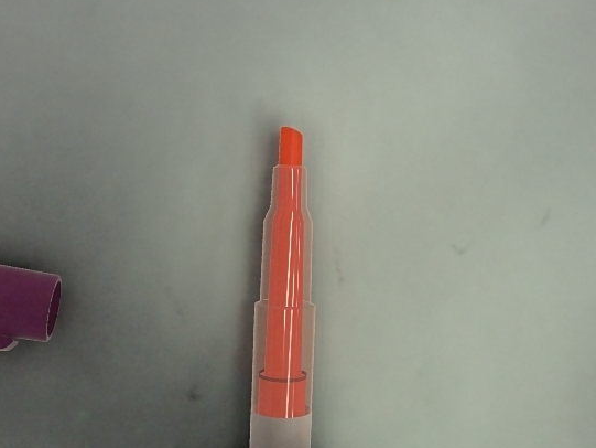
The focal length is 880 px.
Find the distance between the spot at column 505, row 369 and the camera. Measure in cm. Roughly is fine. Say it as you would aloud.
fifteen centimetres
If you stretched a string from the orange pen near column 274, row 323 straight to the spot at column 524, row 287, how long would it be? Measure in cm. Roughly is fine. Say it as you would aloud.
five centimetres
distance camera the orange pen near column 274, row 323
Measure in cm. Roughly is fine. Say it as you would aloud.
fourteen centimetres
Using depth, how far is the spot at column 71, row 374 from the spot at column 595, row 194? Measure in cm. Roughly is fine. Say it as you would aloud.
nine centimetres
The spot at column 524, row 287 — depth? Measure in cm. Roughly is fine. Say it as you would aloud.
fifteen centimetres
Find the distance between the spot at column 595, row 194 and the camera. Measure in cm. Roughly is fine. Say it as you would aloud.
fifteen centimetres
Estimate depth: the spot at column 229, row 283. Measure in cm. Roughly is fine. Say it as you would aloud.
fifteen centimetres
